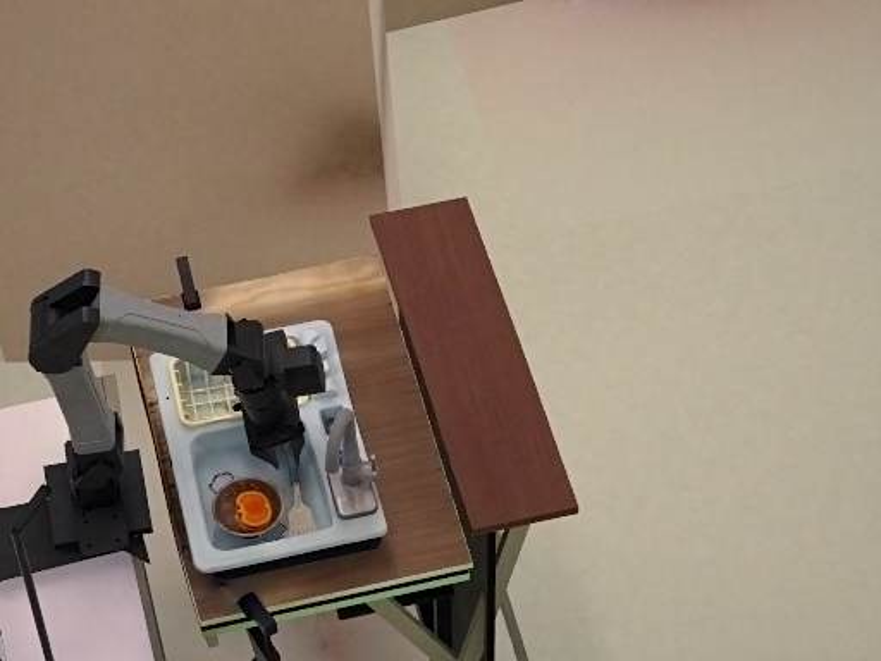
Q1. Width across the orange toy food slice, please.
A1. 0.05 m

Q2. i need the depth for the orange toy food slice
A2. 3.41 m

